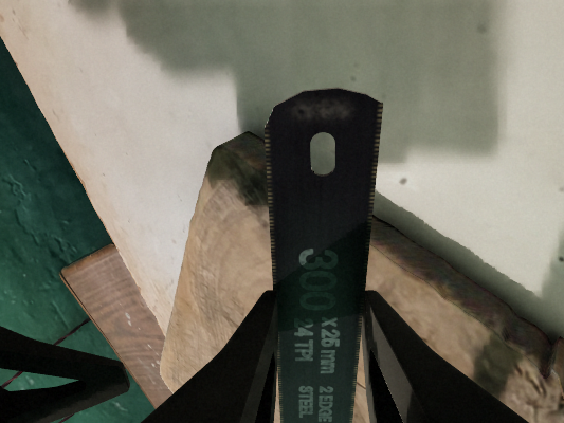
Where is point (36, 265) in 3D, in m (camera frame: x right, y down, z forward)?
(-0.295, 0.066, 0.558)

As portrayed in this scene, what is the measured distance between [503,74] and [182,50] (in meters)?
0.174

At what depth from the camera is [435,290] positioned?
20.1 cm

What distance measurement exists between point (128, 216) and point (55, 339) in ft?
0.910

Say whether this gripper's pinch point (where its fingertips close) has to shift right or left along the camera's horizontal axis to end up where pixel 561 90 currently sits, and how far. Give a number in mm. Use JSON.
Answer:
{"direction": "right", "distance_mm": 90}

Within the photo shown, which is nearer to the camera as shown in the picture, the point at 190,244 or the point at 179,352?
the point at 190,244

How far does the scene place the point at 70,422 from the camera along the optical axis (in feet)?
1.863

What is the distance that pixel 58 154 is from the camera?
1.928ft

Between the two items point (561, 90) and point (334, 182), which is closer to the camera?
point (334, 182)

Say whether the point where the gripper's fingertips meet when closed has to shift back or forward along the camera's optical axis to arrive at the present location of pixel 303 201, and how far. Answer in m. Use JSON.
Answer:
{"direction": "back", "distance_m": 0.020}

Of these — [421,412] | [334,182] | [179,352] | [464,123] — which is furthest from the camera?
[179,352]

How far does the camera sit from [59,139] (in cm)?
39.6

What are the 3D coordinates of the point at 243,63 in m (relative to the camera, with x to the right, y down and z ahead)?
(-0.020, -0.078, 0.238)

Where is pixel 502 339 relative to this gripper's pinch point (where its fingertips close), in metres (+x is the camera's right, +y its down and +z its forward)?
(0.086, 0.031, 0.074)

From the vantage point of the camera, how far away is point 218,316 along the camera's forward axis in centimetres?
31.1

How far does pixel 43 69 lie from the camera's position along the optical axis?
359 mm

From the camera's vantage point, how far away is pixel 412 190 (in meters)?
0.212

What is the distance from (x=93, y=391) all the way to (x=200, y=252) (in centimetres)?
12.1

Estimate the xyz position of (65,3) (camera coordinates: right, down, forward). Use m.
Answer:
(-0.143, -0.137, 0.305)

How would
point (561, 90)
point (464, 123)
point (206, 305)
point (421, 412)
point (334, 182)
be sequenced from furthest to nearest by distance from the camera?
point (206, 305)
point (464, 123)
point (561, 90)
point (334, 182)
point (421, 412)

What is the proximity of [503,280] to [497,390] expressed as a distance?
49 millimetres

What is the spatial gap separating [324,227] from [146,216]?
0.961 feet

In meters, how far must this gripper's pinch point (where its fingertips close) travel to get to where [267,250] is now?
0.133

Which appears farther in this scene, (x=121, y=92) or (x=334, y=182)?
(x=121, y=92)

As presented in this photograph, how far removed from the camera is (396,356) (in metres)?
0.079

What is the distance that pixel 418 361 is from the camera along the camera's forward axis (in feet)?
0.251

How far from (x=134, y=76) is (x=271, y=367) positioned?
24.6 cm
